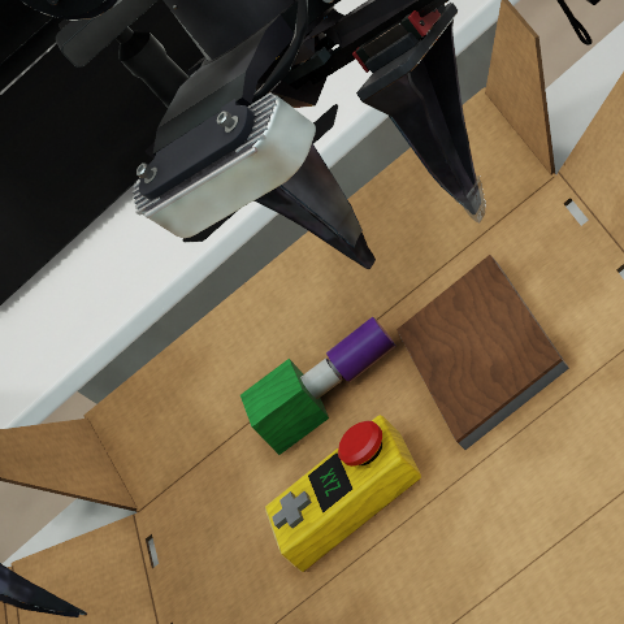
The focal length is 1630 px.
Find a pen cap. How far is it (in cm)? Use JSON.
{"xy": [376, 343], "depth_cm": 80.7}
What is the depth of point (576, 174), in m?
0.815
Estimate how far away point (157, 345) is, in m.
1.208
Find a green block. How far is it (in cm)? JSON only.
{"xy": [282, 406], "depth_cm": 80.1}
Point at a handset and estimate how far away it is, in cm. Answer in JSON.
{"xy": [358, 480], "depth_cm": 73.7}
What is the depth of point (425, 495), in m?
0.732
